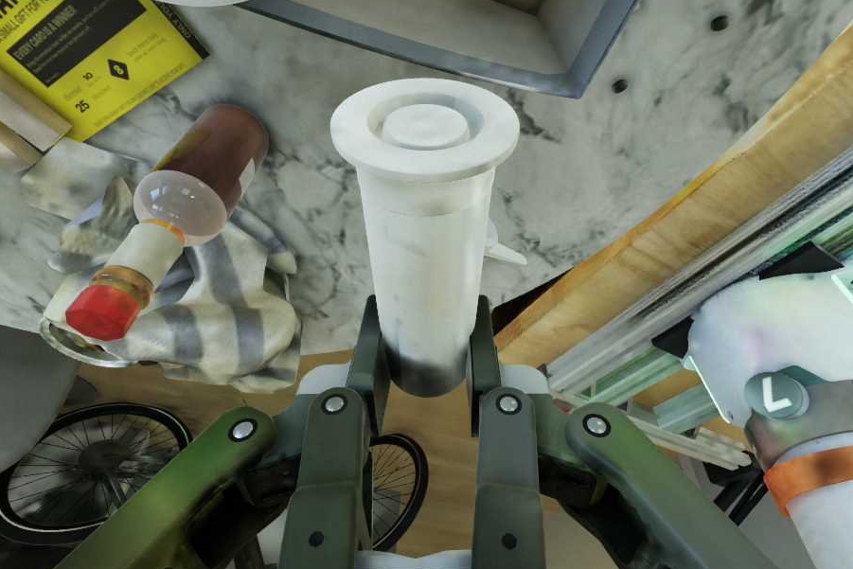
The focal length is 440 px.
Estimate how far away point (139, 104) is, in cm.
31.1
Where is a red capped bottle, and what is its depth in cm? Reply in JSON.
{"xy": [185, 201], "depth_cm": 24.1}
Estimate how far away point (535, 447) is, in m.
0.090
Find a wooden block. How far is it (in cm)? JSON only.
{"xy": [40, 132], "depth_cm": 30.6}
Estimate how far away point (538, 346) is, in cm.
55.5
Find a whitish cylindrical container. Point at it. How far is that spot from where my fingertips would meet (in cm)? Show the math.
Where the fingertips would meet: pixel (428, 317), depth ≈ 14.3 cm
Whitish cylindrical container: pixel (436, 134), depth ≈ 7.9 cm
Forward = object depth - fingertip depth = 7.9 - 14.3 = -6.4 cm
Right of the fingertips ≈ 0.4 cm
Down from the fingertips ≈ -4.1 cm
Total distance = √(forward² + right² + down²) = √((-6.4)² + 0.4² + (-4.1)²) = 7.6 cm
